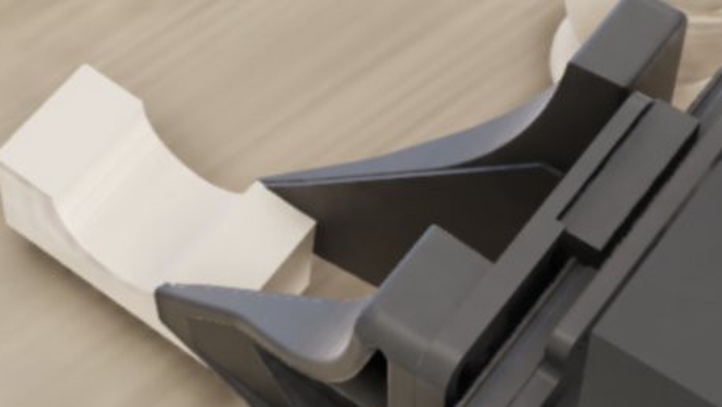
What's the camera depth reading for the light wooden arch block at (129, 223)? Estimated at 0.403 meters.
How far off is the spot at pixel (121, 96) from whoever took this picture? Roughly 0.403 meters from the viewpoint.
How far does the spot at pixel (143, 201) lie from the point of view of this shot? 0.406 meters, roughly.
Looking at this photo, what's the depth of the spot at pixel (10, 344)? The depth is 0.418 meters.
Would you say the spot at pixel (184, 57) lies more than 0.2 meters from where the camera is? yes
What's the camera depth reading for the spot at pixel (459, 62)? It's 0.460 meters away.
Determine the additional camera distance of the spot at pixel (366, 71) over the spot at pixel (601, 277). 0.176 meters farther.
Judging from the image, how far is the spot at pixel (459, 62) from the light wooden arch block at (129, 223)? About 0.099 meters, straight-line.
